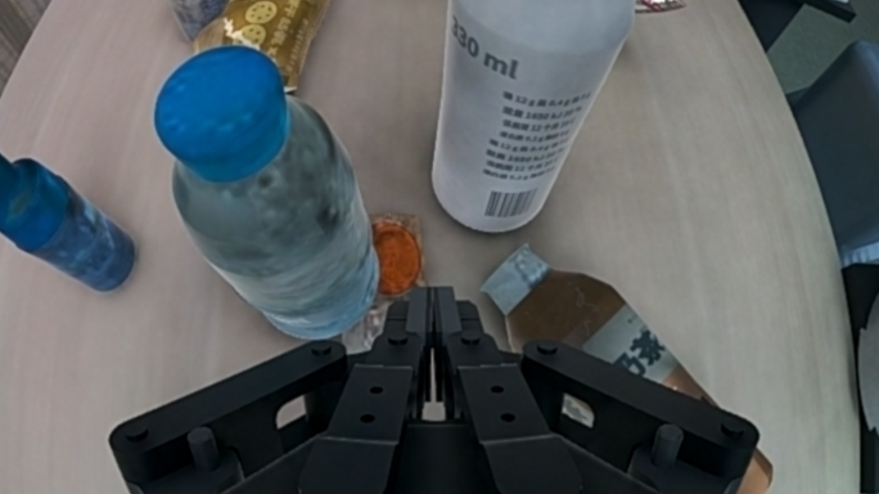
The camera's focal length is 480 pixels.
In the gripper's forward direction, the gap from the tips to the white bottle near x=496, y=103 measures 0.030m.
